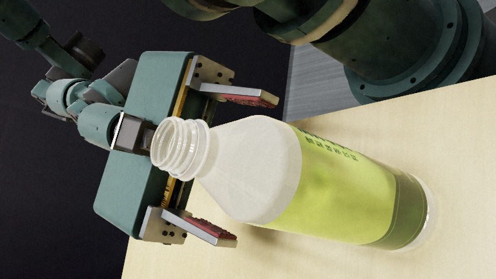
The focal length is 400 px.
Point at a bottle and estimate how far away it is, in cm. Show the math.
Pixel: (329, 196)
Edges: (277, 229), (309, 133)
Apparent size = √((309 − 277)² + (229 − 133)²) = 101 px
Physical size ≈ 5.8 cm
Depth = focal length × physical size / apparent size = 400 × 5.8 / 101 = 23.0 cm
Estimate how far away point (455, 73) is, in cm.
39.6
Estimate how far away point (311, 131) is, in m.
0.421
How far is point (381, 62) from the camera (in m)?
0.392
